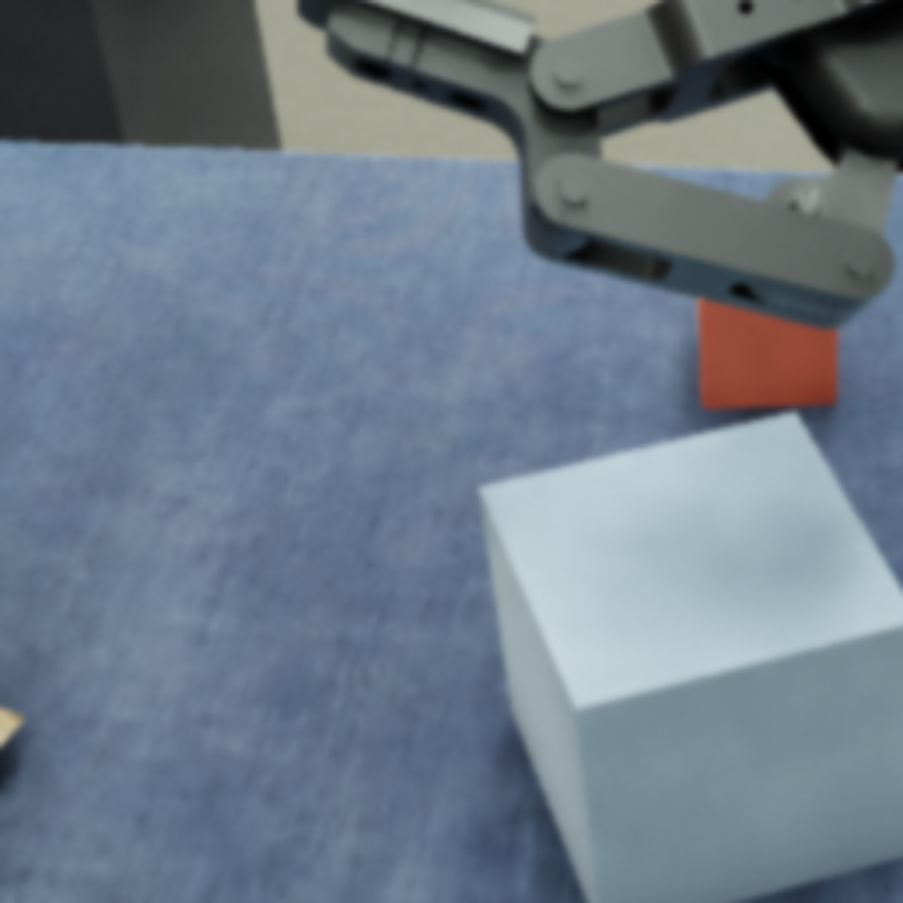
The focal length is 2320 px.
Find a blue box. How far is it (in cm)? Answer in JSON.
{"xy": [729, 656], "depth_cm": 44.0}
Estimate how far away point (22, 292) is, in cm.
66.1
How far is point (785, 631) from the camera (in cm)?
44.5
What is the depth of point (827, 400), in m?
0.61
